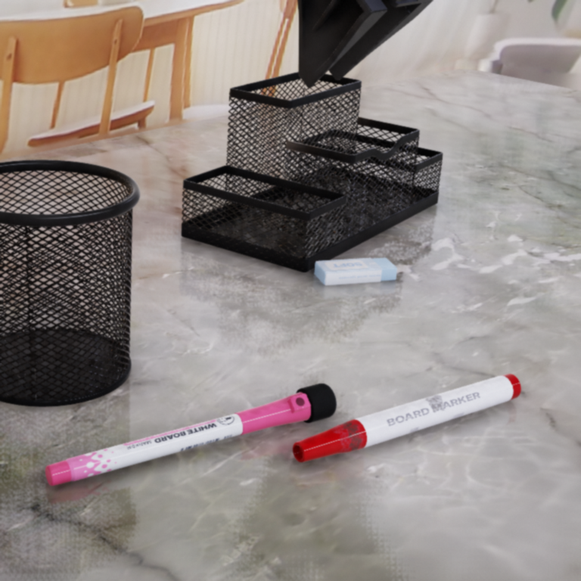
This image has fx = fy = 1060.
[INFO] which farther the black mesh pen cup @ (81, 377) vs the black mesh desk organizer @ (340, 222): the black mesh desk organizer
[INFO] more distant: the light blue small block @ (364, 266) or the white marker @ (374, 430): the light blue small block
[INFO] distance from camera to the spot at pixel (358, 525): 43 cm
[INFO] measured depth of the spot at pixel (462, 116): 115 cm
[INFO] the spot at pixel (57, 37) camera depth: 86 cm
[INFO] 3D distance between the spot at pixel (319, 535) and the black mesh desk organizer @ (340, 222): 32 cm
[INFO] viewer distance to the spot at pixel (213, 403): 52 cm
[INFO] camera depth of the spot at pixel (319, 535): 42 cm
